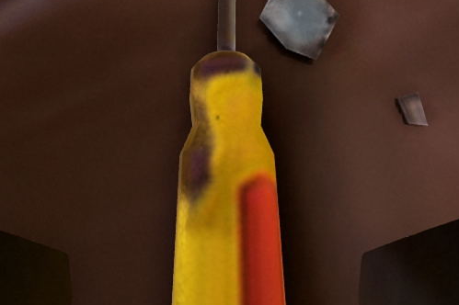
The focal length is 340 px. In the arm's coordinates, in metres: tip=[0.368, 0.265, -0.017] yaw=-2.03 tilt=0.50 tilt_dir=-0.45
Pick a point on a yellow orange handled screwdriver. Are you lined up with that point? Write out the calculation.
Yellow orange handled screwdriver: pixel (220, 272)
Going straight down, the gripper lands at: (215, 268)
Error right in the picture ≈ 0.001 m
Error up in the picture ≈ 0.000 m
Picture right, in the arm's axes = (cos(yaw), sin(yaw)) = (cos(-2.03), sin(-2.03)) = (-0.443, -0.896)
Picture up, in the arm's axes = (-sin(yaw), cos(yaw)) = (0.896, -0.443)
Move = error right × picture right + error up × picture up = 0.001 × (-0.443, -0.896) + 0.000 × (0.896, -0.443) = (0.000, -0.001) m
Target = tip + move = (0.368, 0.265) + (0.000, -0.001) = (0.368, 0.264) m
Distance to move = √(0.000² + (-0.001)²) = 0.001 m
Lined up (within 0.02 m)? 0.001 < 0.02, so yes
